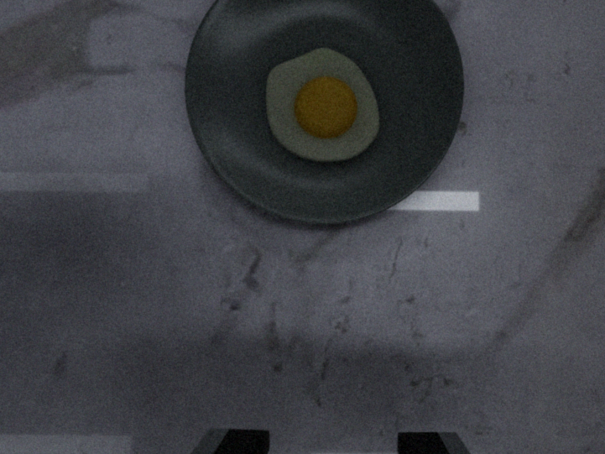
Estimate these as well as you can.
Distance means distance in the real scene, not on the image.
Operator: Report the point-to-point distance between the spot at x=456, y=398 and the spot at x=370, y=28.
Robot: 0.265 metres
Operator: What's the range from the camera to the spot at x=557, y=20?
Robot: 0.194 metres
Operator: Depth to the spot at x=179, y=315, please.
Robot: 0.221 metres
Operator: Work out how far the spot at x=557, y=20 is from the spot at x=510, y=105.
Robot: 0.072 metres
Operator: Looking at this photo, what's the depth of the spot at x=510, y=105?
Robot: 0.195 metres
Operator: Camera distance of the spot at x=456, y=398?
Robot: 0.188 metres
Operator: Could you work out the distance between the spot at x=179, y=315 and the spot at x=404, y=180?
Robot: 0.181 metres
